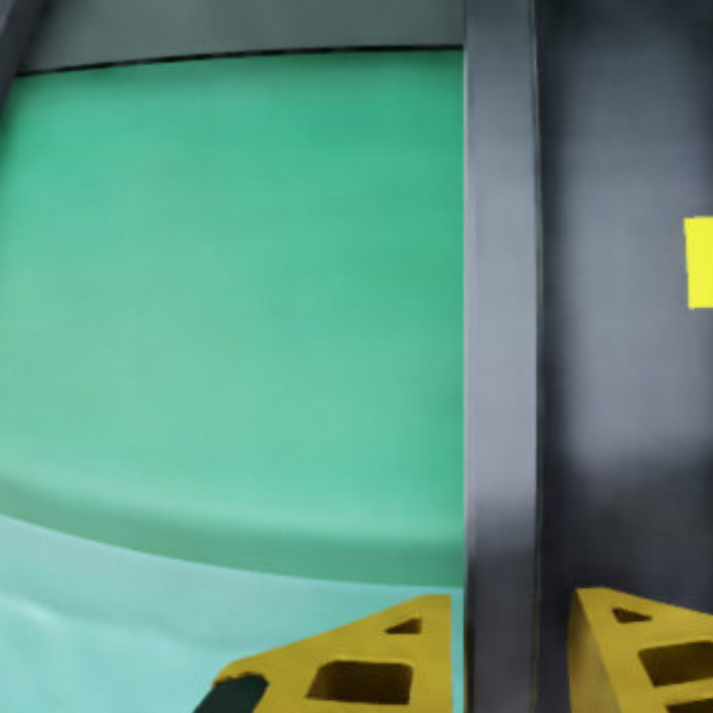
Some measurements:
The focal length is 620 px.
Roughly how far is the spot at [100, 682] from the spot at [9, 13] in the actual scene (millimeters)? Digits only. 194
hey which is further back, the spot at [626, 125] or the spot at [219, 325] spot at [219, 325]
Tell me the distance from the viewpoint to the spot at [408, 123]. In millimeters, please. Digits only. 132
